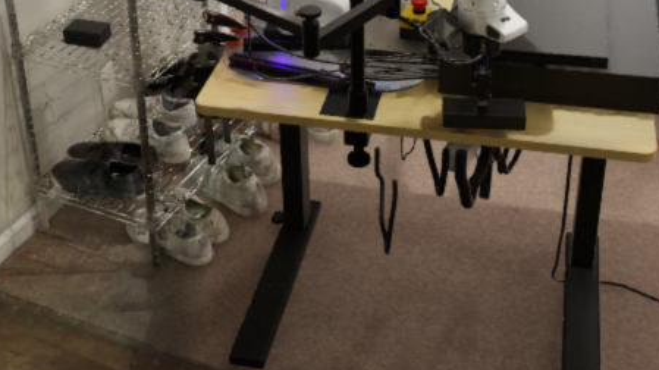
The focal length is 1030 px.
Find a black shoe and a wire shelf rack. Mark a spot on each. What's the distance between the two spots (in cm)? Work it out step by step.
Black shoe: at (99, 175), depth: about 275.5 cm
Wire shelf rack: at (134, 19), depth: about 239.2 cm
Offset in the image plane: about 43.7 cm
Depth offset = 275.5 - 239.2 = 36.3 cm
Straight-line distance = sqrt(offset in the image plane^2 + depth offset^2) = sqrt(43.7^2 + 36.3^2) = 56.8 cm
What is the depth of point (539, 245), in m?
2.787
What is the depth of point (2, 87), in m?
2.665
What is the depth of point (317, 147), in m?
3.226
